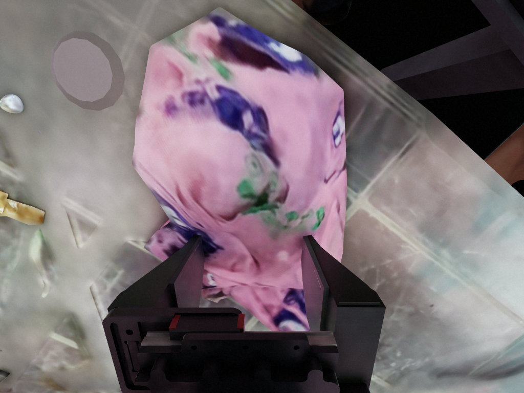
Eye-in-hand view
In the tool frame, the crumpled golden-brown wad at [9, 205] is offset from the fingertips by 7.8 inches left, 1.1 inches up and 0.6 inches forward.
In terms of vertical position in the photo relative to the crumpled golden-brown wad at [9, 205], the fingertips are further down.
